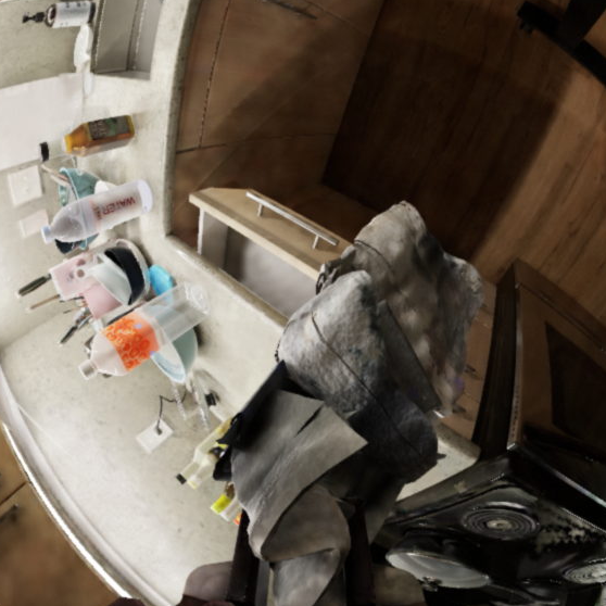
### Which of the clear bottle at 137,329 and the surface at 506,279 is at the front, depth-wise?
The clear bottle at 137,329.

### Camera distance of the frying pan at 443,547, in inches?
Roughly 17.6 inches.

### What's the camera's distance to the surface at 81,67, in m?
Roughly 0.558 meters.

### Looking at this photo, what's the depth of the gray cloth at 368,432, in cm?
Roughly 10.9 centimeters.

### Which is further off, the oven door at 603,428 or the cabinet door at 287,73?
The cabinet door.

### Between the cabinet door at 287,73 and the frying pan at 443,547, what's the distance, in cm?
Roughly 117.0 centimeters.

